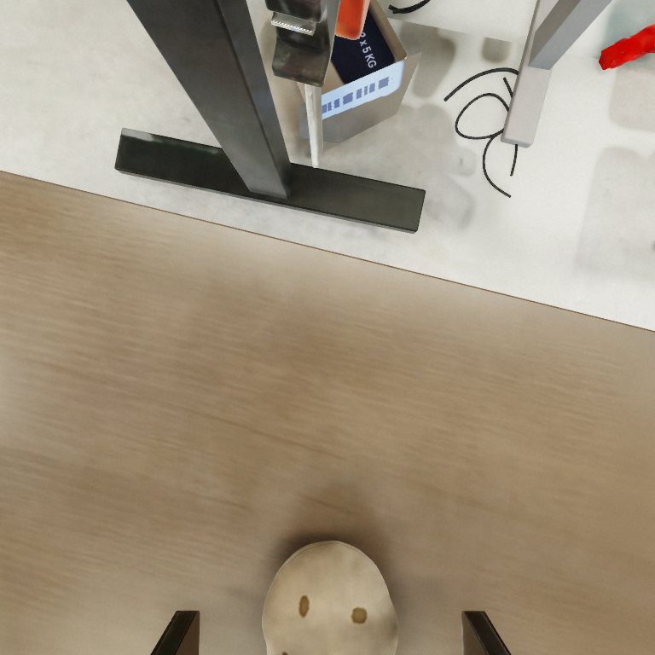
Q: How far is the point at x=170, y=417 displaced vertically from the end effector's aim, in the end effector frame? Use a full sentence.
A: The up/down move of the end effector in its own frame that lines it up with the point at x=170, y=417 is 6.9 cm up.
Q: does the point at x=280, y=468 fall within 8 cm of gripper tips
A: yep
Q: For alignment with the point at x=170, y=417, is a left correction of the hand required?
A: yep
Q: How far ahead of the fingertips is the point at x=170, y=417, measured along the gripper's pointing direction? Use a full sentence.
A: Along the gripper's pointing direction, the point at x=170, y=417 lies ahead of the fingertips by 1.1 cm.
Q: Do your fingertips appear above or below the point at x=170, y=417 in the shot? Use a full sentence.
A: The fingertips appear below the point at x=170, y=417 in the shot.
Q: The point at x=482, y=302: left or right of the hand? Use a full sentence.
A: Aligning the TCP with the point at x=482, y=302 requires a shift to the right.
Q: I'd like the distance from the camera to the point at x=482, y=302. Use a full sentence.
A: The distance from the camera to the point at x=482, y=302 is 16.7 cm.
